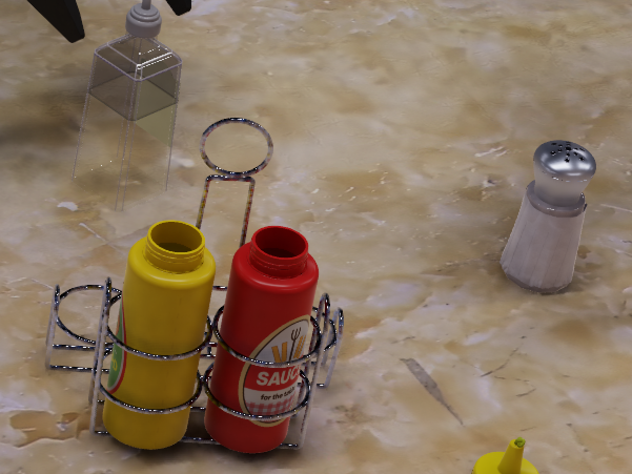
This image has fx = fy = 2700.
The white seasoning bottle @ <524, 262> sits 1.6 m from the camera.
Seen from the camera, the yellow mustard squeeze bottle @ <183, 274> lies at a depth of 1.4 m.
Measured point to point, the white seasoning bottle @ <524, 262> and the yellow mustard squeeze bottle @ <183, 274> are 0.3 m apart.
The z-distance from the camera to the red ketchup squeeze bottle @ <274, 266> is 1.4 m.
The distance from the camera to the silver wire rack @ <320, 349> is 1.4 m.
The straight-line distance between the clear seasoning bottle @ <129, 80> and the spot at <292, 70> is 0.2 m.
